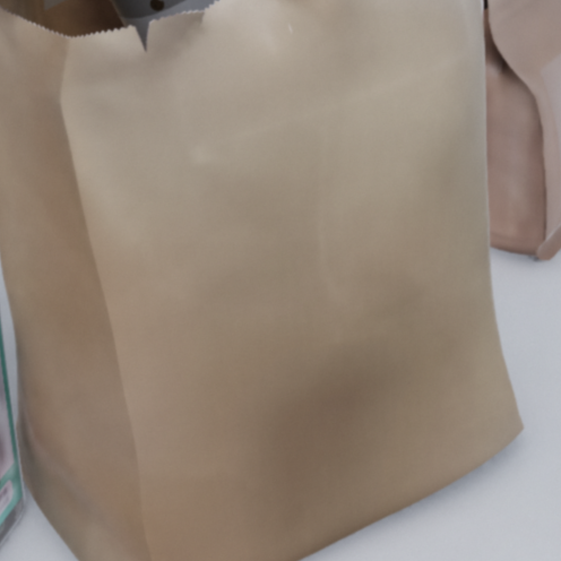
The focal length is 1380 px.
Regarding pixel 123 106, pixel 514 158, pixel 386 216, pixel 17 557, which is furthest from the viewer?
pixel 514 158

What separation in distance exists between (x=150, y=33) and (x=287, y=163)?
7.3cm

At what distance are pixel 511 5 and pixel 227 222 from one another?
34.7cm

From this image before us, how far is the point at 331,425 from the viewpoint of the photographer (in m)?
0.57

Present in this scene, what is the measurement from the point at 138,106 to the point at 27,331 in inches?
4.93

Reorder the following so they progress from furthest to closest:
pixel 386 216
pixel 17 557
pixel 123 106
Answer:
1. pixel 17 557
2. pixel 386 216
3. pixel 123 106

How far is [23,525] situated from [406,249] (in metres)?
0.23

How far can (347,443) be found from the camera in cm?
58.6

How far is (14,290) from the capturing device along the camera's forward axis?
0.54 m

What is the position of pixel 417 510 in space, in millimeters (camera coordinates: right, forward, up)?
(63, 637, -106)

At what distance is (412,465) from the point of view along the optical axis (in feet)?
2.02

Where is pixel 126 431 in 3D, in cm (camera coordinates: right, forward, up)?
(-5.9, 53.1, -5.8)

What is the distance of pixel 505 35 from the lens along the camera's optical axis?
772 millimetres

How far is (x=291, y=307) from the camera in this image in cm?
52.3

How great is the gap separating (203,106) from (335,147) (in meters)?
0.06

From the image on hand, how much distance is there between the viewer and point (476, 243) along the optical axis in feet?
1.93

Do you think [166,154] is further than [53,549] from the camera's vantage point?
No

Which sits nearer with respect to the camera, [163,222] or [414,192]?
[163,222]

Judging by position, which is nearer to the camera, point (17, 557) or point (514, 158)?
point (17, 557)

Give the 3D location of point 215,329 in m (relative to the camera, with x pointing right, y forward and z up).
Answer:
(-0.024, 0.515, -0.018)

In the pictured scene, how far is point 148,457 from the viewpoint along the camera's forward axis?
0.54m

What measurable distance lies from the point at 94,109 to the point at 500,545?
28.6cm

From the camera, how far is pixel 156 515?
1.823 feet
